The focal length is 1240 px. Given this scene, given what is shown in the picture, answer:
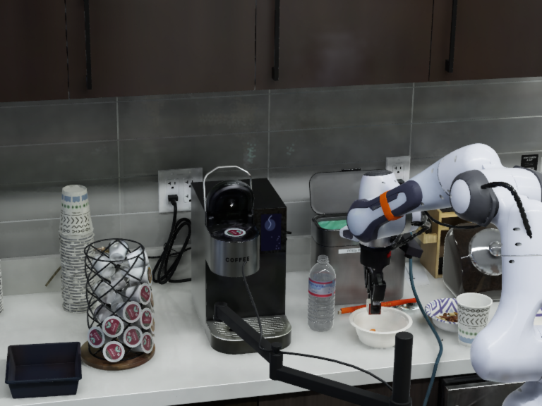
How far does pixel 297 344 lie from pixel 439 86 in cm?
85.4

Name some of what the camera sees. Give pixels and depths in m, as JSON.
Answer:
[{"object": "dark navy tray", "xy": [40, 371], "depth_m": 2.892}, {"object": "teal power cable", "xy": [440, 354], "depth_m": 2.971}, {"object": "coffee pod holder", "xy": [127, 348], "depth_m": 2.974}]

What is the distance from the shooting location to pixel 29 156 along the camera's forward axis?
3.196 metres

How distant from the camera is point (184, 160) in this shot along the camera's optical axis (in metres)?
3.301

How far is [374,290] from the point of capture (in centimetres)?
295.9

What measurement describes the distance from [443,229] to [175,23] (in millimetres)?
1011

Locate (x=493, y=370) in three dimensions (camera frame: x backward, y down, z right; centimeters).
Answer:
(-239.2, 32.3, 42.9)

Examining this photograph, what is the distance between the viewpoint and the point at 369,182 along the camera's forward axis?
2.901 m

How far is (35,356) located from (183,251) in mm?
574

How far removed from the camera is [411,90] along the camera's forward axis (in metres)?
3.389

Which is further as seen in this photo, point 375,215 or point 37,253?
point 37,253

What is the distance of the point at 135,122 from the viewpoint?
10.610 ft

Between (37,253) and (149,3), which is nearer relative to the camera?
(149,3)

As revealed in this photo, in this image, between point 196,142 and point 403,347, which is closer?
point 403,347

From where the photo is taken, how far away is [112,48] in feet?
9.279

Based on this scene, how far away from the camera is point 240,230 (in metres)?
2.953

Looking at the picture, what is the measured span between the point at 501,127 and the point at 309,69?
2.555ft

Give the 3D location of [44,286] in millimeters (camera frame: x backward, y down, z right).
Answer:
(-3308, 223, -604)
